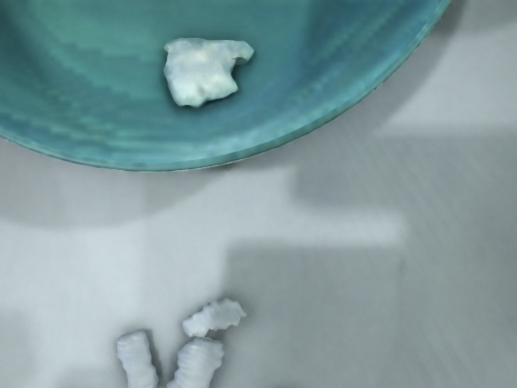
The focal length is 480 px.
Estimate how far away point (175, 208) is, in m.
0.188
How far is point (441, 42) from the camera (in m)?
0.187
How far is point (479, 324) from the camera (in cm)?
19.0
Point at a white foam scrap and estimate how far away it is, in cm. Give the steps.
Location: (197, 80)
Opposite edges: (208, 40), (208, 101)
Apparent size = 101 - 40 = 61 px
Actual size ~ 2.3 cm
Distance from the camera = focal length * actual size / apparent size = 480 * 2.3 / 61 = 18.1 cm
